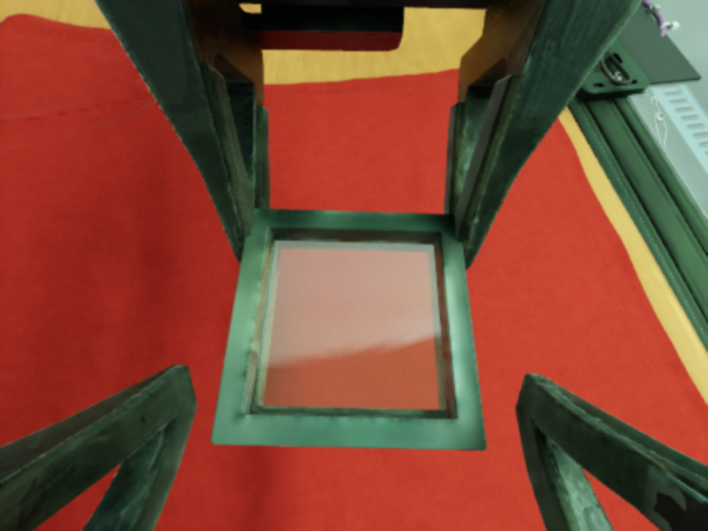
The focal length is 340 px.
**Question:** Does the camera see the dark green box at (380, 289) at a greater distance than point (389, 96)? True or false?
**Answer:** false

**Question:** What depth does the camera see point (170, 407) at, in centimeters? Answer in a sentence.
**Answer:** The estimated depth of point (170, 407) from the camera is 8.0 cm.

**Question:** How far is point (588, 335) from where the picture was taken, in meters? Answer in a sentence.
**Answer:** Point (588, 335) sits 0.244 m from the camera.

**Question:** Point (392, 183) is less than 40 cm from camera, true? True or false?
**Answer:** true

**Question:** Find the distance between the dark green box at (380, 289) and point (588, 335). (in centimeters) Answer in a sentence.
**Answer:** Measured in 3D, the distance from the dark green box at (380, 289) to point (588, 335) is 21.1 cm.

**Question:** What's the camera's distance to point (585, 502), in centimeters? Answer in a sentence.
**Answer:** The z-distance from the camera to point (585, 502) is 7.5 cm.

